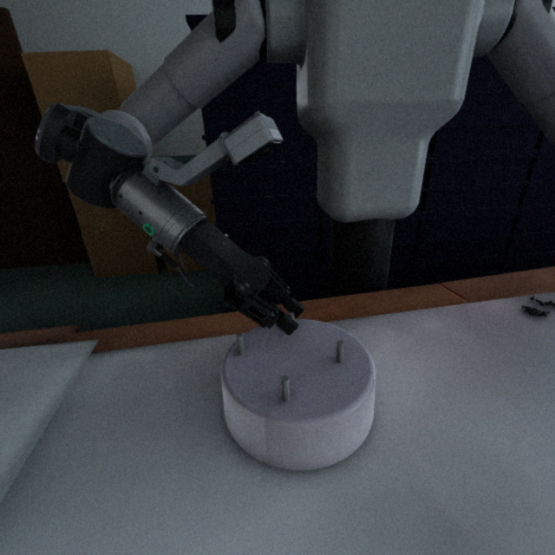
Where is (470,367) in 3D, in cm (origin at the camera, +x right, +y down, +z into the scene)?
(22.8, 10.6, 34.2)

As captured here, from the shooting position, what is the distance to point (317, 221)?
164.4 centimetres

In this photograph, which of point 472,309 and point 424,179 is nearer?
point 472,309

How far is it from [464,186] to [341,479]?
1844mm

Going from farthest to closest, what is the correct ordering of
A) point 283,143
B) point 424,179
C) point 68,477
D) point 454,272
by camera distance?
point 454,272
point 424,179
point 283,143
point 68,477

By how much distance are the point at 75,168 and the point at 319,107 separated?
348 millimetres

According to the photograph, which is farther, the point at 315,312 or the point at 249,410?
the point at 315,312

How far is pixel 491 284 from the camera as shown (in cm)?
53.9

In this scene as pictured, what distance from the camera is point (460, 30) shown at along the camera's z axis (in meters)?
0.413

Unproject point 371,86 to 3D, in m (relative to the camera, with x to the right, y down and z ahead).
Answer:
(0.140, -0.285, 0.432)

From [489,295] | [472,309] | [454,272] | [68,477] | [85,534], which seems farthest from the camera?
[454,272]

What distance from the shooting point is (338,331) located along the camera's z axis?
1.077 ft

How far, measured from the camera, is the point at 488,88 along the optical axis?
4.765 ft

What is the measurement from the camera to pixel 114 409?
30.8cm

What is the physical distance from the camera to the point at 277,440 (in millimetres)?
232

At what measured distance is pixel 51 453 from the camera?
0.871 feet

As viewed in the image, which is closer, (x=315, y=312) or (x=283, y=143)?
(x=315, y=312)

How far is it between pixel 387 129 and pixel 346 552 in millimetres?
524

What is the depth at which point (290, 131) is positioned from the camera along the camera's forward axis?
4.737 feet

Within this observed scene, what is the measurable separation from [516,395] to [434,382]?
0.255ft

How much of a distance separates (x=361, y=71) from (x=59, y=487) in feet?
1.941

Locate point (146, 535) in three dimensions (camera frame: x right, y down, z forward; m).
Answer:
(-0.093, 0.183, 0.206)

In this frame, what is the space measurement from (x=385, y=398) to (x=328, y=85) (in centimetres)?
43.4
